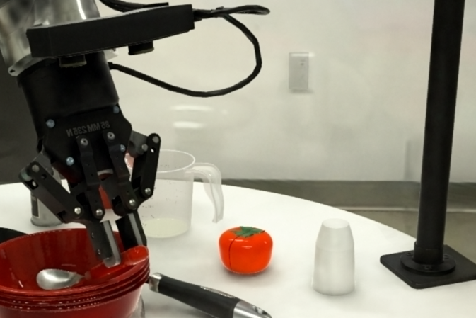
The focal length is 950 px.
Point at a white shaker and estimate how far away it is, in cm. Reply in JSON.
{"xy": [338, 275], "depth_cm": 94.6}
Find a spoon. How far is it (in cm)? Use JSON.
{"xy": [131, 257], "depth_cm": 75.7}
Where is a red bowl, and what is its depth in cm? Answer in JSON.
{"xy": [119, 285], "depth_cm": 83.1}
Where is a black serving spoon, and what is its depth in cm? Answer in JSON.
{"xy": [160, 284], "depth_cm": 93.3}
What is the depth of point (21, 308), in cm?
82.2
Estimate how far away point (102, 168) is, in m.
0.78
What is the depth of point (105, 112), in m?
0.79
